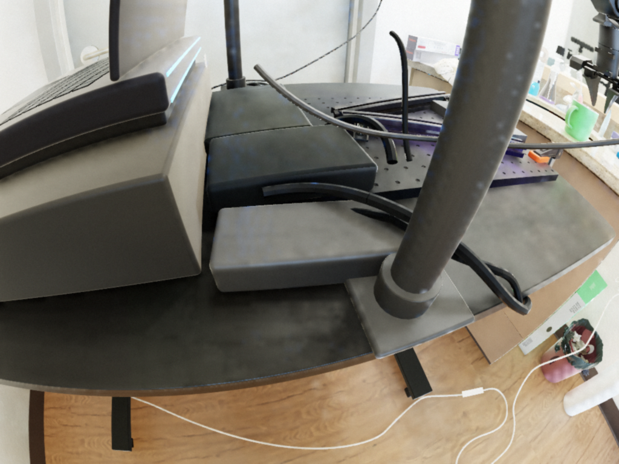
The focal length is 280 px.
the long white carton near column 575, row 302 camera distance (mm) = 635
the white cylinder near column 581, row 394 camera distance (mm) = 597
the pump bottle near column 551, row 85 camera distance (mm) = 678
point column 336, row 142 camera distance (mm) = 266
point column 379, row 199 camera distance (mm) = 189
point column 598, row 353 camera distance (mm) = 616
